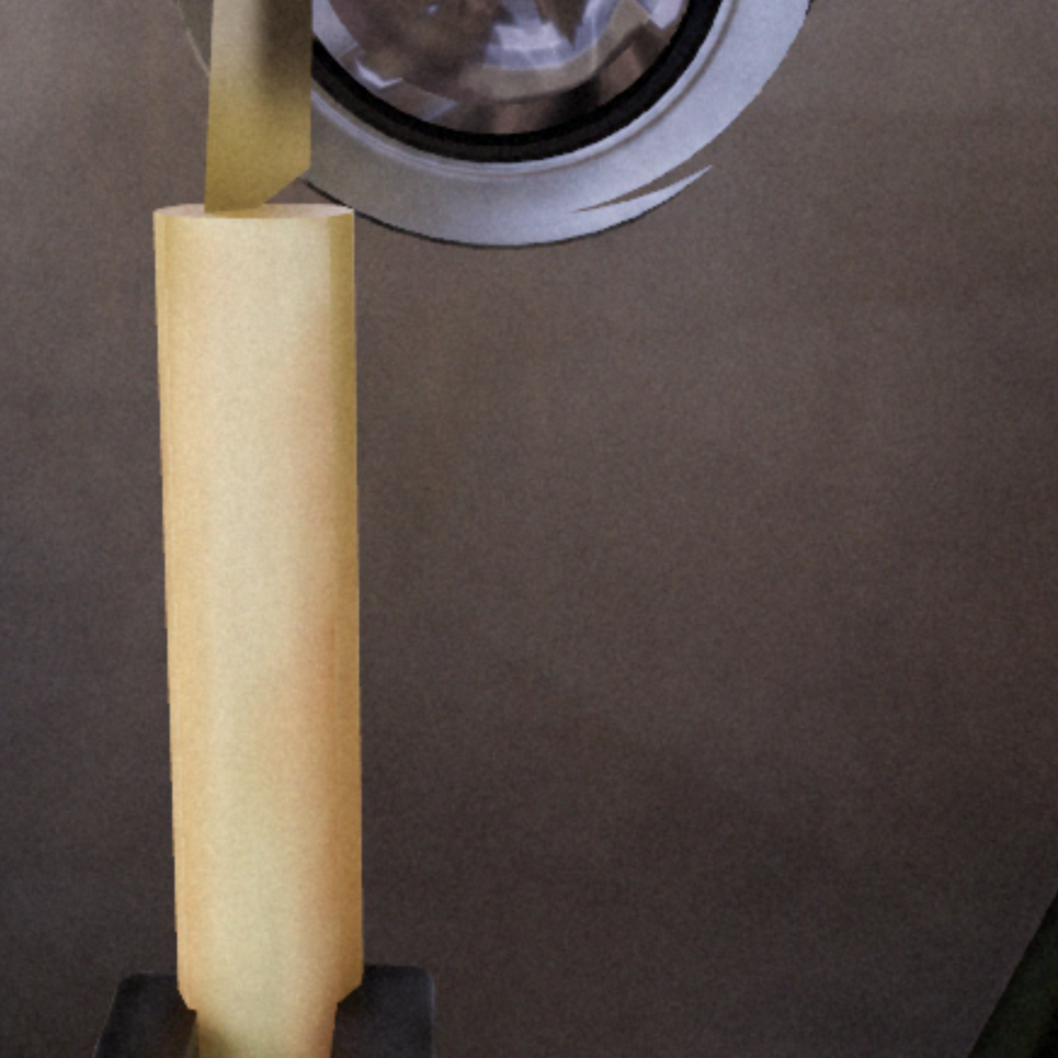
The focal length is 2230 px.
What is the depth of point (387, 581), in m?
0.390
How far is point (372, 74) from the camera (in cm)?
37.8
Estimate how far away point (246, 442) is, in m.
0.144
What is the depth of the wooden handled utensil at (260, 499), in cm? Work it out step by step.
Real size: about 1.3 cm
Endpoints: (162, 501), (356, 498)
Apparent size = sqrt((356 - 162)^2 + (501 - 498)^2) = 194 px
Depth = focal length * real size / apparent size = 2230 * 1.3 / 194 = 14.9 cm
